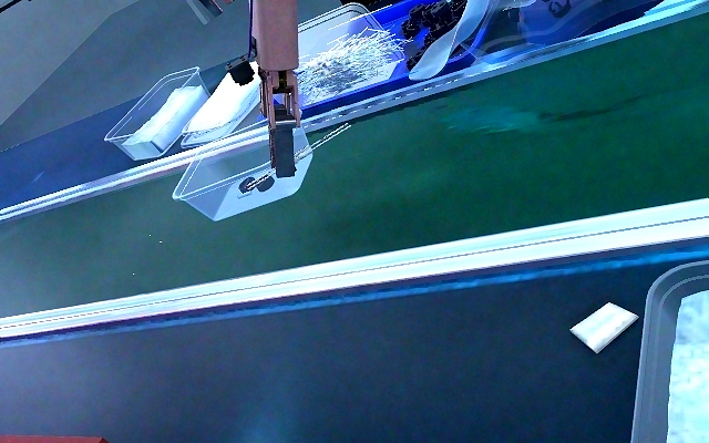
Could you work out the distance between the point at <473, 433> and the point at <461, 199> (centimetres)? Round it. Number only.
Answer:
30
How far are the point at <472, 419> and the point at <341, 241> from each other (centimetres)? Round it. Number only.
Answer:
34
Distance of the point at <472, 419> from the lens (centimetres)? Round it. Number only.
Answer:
60
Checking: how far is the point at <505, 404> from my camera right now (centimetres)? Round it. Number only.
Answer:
60
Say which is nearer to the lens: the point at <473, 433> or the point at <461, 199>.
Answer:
point at <473, 433>
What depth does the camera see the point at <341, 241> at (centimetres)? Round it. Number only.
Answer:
90
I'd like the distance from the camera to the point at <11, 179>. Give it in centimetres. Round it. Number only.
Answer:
186
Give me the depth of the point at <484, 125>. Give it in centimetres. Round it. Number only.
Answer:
92
